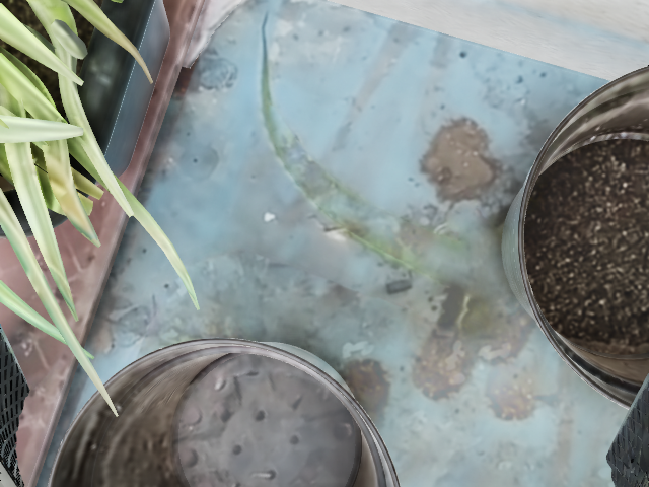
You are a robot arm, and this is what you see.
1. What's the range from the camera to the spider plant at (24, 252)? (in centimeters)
The spider plant at (24, 252) sits about 26.8 centimeters away.
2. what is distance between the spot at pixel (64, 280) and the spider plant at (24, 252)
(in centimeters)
1.9 centimeters or so.
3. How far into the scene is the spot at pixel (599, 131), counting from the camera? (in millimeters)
Estimated at 364 millimeters.
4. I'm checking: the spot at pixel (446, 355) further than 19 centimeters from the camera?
Yes.
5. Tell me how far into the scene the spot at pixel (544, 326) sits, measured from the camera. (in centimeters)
Roughly 28.8 centimeters from the viewpoint.
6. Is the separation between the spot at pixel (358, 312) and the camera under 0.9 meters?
Yes.
